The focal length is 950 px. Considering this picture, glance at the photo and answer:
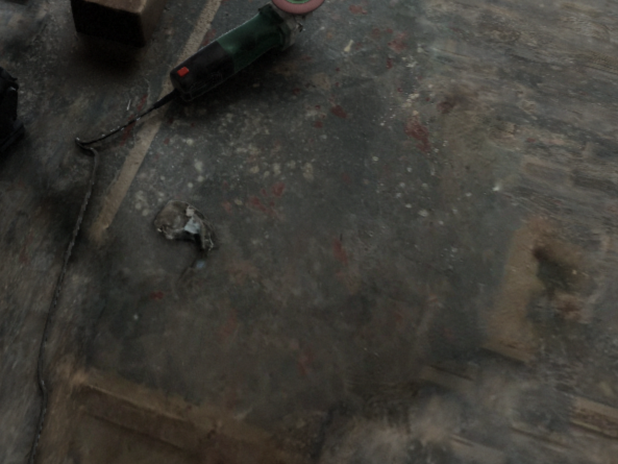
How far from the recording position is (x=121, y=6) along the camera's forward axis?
166.9 centimetres

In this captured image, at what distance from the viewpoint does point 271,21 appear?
1695mm

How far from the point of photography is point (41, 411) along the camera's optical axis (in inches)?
56.29

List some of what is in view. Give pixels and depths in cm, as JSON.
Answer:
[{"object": "grinder cord", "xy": [69, 250], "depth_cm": 155.0}, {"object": "dirty grey rag", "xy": [187, 224], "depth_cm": 158.6}, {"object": "green angle grinder", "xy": [232, 56], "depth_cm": 167.4}]

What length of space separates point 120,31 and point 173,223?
1.311ft

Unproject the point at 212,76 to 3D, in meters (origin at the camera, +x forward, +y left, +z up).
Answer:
(1.671, 0.173, 0.277)

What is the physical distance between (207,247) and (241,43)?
383 mm

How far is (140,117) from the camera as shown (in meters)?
1.667

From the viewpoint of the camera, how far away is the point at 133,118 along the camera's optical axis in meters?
1.662

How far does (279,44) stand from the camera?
1.733m

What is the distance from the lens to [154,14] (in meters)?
1.743

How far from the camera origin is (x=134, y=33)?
67.57 inches

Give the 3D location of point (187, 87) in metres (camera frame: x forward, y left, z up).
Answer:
(1.653, 0.215, 0.256)

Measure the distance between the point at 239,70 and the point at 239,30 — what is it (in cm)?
7.2

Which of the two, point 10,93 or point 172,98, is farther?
point 172,98

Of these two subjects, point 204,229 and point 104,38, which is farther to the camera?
point 104,38

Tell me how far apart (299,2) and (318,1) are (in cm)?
3.5
